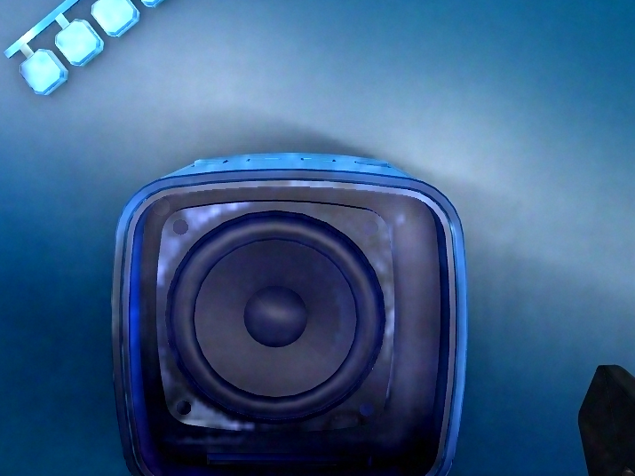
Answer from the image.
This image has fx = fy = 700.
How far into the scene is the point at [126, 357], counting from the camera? around 14.7 cm
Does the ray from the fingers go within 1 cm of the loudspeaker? no
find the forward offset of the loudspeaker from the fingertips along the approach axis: around 3.4 cm
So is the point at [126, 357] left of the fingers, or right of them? left
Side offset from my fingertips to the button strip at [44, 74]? left 6.7 cm
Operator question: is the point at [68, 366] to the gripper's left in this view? yes
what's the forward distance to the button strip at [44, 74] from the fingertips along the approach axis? around 10.9 cm
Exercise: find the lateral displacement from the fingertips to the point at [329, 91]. right 1.3 cm
